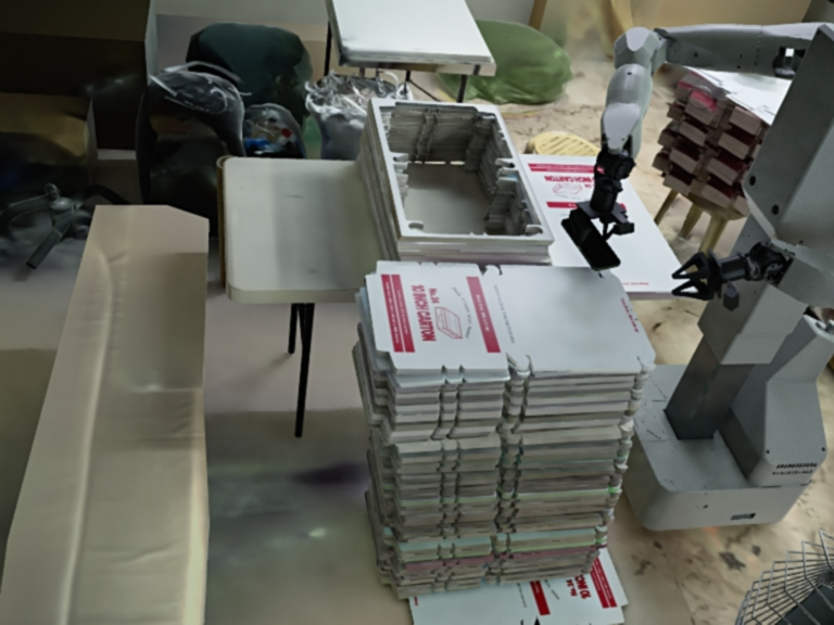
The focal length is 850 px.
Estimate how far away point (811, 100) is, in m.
1.859
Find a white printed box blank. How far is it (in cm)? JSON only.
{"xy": [417, 334], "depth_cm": 180.8}
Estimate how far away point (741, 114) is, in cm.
292.9
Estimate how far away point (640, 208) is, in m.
2.559
